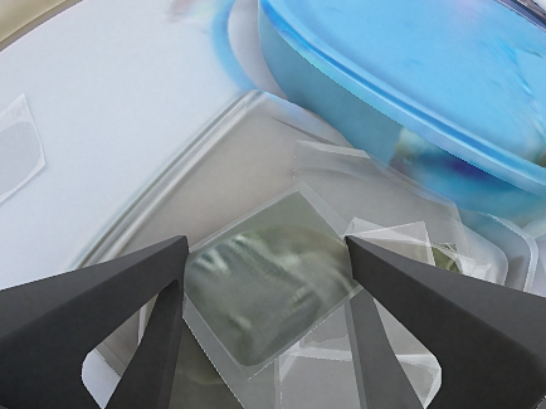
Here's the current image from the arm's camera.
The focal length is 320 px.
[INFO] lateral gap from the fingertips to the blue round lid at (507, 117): 5 inches to the right
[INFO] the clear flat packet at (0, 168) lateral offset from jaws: 7 inches to the left
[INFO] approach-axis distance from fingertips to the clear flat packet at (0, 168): 3 inches
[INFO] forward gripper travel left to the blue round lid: 2 inches
